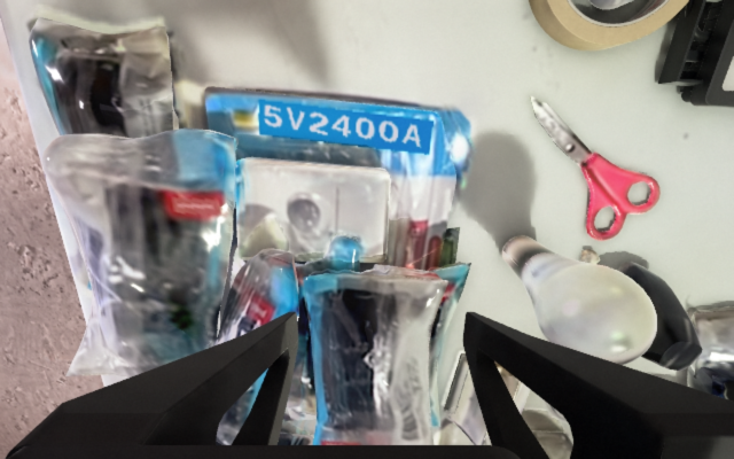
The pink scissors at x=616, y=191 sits two hundred forty millimetres from the camera.
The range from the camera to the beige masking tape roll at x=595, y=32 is one hundred ninety-four millimetres.
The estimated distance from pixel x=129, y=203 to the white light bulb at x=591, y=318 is two hundred forty-five millimetres.
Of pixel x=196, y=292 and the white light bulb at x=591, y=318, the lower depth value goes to the white light bulb at x=591, y=318.
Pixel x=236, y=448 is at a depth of forty-three millimetres.
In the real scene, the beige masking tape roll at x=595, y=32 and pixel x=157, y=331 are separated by three hundred twenty-three millimetres, point to point.
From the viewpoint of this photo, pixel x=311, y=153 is two hundred thirty-one millimetres away.
